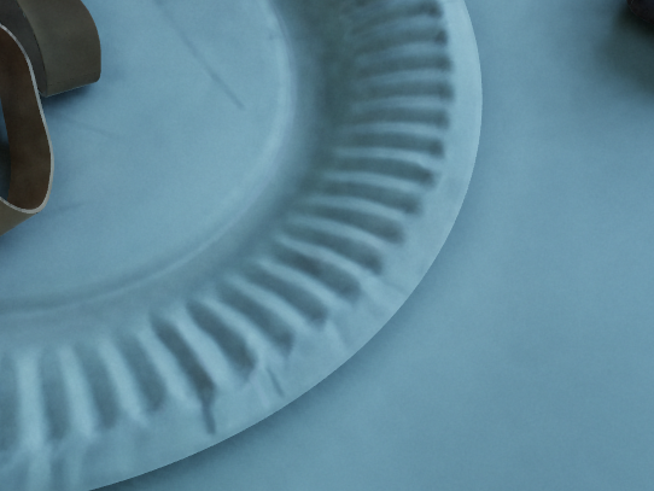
The range from the camera to the rubber band seen at (x=63, y=30) is 25.7 centimetres.
Of the spot at (x=539, y=174) and the spot at (x=18, y=250), the one nearer the lens is the spot at (x=18, y=250).
In camera coordinates, the spot at (x=576, y=331) has a depth of 26.0 centimetres.
The camera sees the spot at (x=64, y=237) at a depth of 24.8 centimetres.
